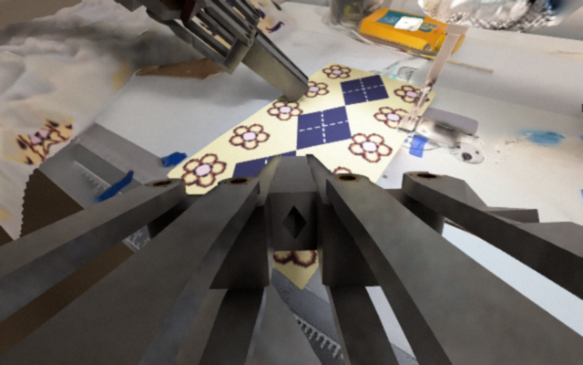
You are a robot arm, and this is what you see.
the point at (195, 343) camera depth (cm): 10.3
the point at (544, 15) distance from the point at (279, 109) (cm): 17.0
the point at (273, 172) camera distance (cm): 8.0
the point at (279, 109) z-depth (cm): 20.8
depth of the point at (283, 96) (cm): 22.5
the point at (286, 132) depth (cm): 18.7
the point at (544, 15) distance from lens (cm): 9.3
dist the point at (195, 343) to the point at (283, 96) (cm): 21.4
